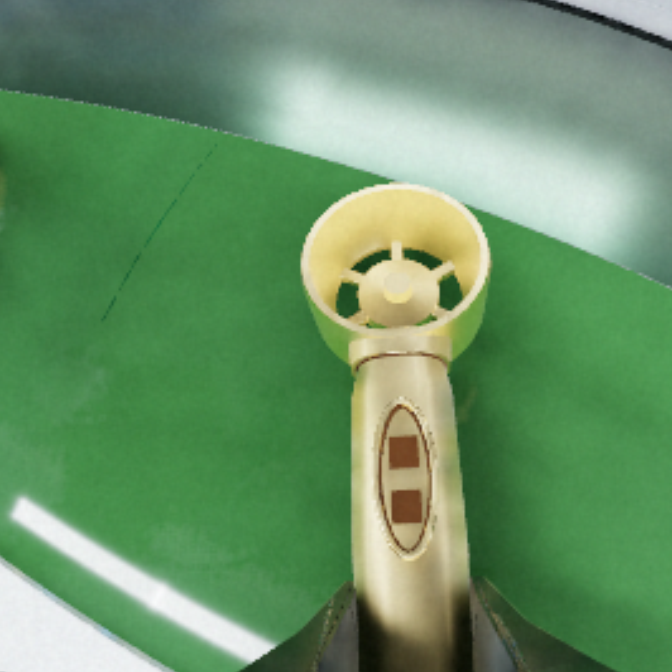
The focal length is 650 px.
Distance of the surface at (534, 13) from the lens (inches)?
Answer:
10.1 in
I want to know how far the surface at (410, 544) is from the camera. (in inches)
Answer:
5.0 in
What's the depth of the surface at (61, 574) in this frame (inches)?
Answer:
7.5 in
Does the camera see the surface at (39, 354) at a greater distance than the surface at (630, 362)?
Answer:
Yes
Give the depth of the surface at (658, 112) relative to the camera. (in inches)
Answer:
8.9 in
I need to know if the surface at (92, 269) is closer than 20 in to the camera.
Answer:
Yes
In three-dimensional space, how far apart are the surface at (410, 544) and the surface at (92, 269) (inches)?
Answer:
6.6 in
